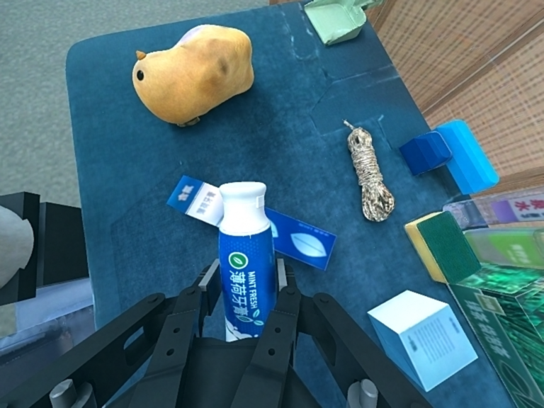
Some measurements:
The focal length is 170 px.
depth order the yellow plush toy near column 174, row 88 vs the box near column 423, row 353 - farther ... the yellow plush toy
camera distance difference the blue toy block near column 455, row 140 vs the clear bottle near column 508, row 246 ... 4.1 cm
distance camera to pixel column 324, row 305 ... 8.9 cm
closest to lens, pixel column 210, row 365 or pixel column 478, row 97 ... pixel column 210, row 365
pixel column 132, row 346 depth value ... 8.8 cm
